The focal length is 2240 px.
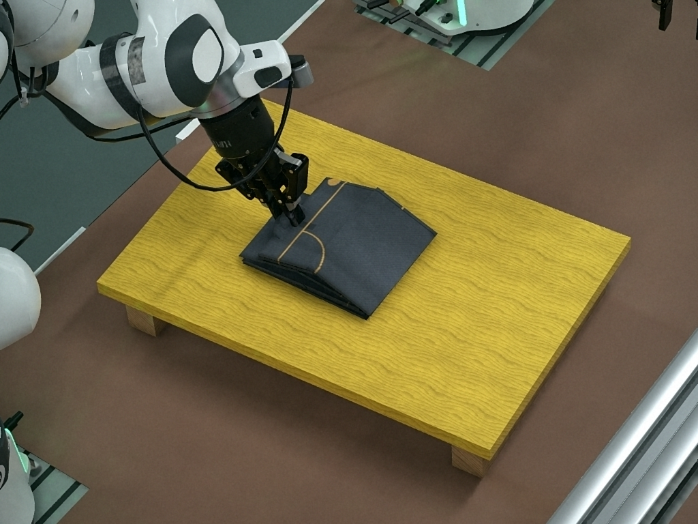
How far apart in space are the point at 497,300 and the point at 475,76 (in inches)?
19.19

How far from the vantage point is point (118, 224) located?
2.87 meters

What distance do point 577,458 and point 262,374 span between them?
0.39 metres

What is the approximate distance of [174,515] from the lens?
2.56m

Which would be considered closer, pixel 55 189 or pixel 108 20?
pixel 55 189

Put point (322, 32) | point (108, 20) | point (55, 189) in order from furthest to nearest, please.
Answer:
point (108, 20) → point (55, 189) → point (322, 32)

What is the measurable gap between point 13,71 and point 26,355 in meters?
0.64

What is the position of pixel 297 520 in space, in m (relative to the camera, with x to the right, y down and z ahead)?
(-0.059, 0.294, 2.546)

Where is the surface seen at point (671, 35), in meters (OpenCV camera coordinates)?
(0.439, -0.308, 3.049)

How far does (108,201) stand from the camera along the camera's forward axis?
393.1cm

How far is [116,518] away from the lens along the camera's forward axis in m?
2.56

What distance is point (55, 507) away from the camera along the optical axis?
2582mm

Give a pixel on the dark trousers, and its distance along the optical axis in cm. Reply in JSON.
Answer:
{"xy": [367, 240], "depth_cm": 265.4}

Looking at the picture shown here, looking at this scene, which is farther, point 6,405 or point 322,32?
point 322,32

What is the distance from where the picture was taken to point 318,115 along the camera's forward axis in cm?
298.2

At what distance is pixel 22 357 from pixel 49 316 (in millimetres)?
69

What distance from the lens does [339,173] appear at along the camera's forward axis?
9.124 ft

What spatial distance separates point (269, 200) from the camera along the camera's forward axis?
105.27 inches
